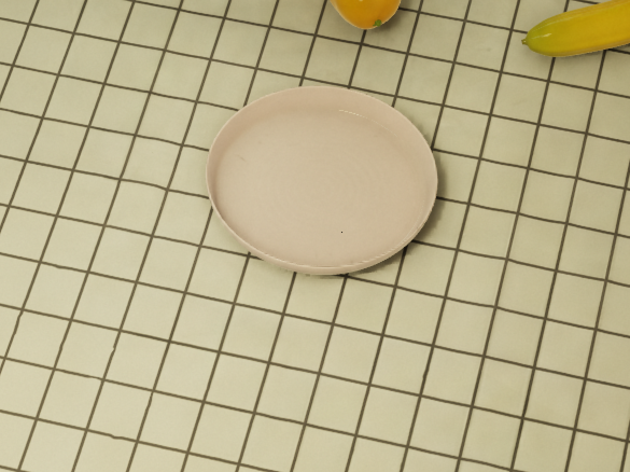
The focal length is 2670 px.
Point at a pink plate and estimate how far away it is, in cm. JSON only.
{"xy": [364, 172], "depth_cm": 214.8}
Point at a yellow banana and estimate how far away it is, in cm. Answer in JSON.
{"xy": [570, 32], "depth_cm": 219.2}
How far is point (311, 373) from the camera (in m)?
2.039
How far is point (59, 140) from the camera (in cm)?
217.9
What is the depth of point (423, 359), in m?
2.045
